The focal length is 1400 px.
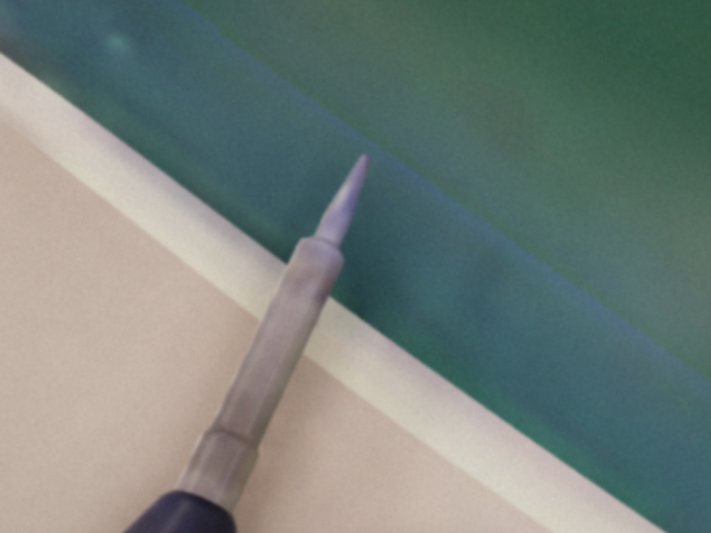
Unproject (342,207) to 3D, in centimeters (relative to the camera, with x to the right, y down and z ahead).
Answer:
(-0.2, -0.9, 21.2)

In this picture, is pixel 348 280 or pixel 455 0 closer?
pixel 348 280

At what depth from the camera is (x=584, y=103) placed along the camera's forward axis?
0.243 m

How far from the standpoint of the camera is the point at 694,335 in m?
0.222

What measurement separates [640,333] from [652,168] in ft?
0.102

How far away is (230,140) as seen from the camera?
0.242 m

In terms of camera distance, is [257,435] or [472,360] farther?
[472,360]

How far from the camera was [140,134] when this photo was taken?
9.56 inches

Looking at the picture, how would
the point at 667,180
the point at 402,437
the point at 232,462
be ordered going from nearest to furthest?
the point at 232,462
the point at 402,437
the point at 667,180

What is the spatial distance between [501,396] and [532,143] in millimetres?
47

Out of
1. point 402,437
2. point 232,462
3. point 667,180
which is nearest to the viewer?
point 232,462

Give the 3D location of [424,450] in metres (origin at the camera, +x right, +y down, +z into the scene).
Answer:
(0.010, 0.028, 0.212)

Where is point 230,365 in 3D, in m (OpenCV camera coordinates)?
(-0.020, 0.016, 0.220)

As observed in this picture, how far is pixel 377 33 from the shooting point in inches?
9.90

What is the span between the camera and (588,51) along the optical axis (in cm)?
24.8

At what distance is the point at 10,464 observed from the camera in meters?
0.214

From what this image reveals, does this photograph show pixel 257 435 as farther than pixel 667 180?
No

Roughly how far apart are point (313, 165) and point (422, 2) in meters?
0.039

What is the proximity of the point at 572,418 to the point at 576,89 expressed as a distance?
0.062 m

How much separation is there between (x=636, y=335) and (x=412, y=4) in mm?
75

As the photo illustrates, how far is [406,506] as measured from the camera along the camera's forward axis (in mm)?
208

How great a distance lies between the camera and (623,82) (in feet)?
0.804

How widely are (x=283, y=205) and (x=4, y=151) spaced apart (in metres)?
0.048
